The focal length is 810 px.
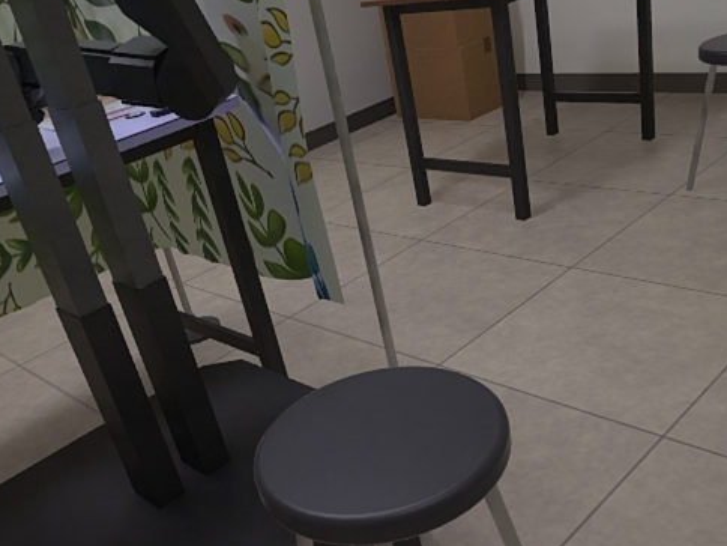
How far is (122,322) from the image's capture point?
264.5cm

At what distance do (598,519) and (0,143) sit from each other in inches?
44.09

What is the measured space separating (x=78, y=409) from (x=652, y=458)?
4.825ft

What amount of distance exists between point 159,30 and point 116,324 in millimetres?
443

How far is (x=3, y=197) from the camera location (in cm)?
142.4

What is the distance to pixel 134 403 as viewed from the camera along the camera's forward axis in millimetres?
1225

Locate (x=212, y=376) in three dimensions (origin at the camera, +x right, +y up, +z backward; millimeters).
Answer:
(-308, -213, -1654)

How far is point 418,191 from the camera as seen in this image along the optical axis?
3.06m

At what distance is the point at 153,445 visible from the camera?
4.132 ft

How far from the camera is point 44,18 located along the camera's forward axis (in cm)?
106.4

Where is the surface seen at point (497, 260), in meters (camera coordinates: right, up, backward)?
(0.417, 0.036, -2.494)

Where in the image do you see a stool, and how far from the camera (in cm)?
[430,458], 91.1 cm

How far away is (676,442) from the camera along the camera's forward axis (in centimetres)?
154.5

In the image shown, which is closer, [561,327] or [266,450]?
[266,450]

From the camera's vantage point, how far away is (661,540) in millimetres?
1323

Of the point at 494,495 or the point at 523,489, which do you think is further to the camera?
the point at 523,489

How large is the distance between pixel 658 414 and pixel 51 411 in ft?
5.11

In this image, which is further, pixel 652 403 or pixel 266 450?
pixel 652 403
